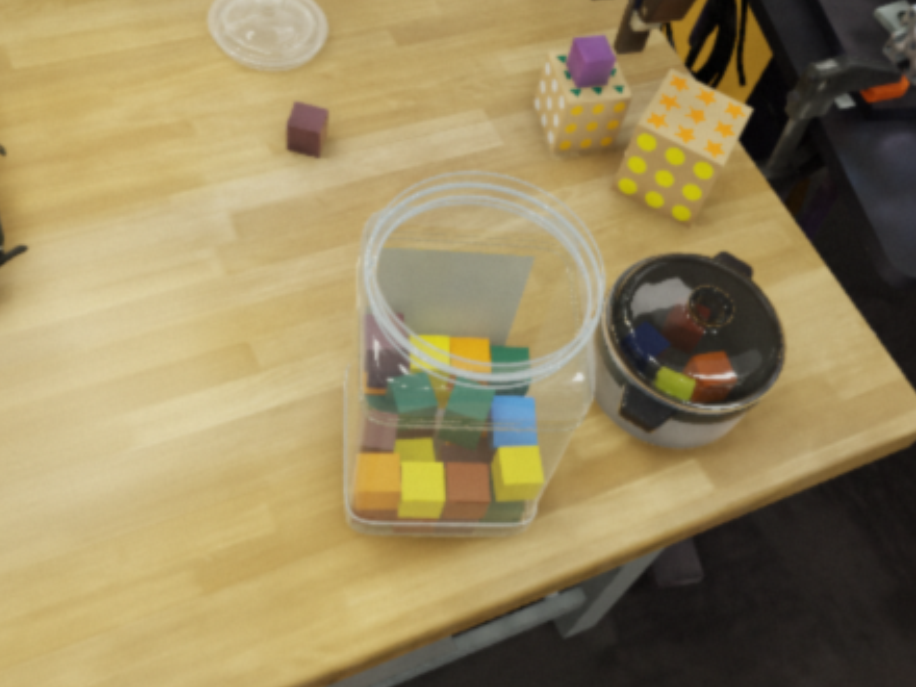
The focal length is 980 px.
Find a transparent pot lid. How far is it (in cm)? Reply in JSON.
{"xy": [681, 352], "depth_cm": 61.9}
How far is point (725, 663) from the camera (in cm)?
141.2
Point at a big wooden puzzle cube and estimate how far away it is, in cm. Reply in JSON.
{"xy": [673, 119], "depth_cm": 71.9}
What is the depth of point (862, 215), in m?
0.755
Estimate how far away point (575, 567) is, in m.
0.625
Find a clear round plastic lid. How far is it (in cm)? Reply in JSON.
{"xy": [250, 30], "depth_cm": 76.0}
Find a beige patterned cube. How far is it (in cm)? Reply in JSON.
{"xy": [586, 119], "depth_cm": 75.3}
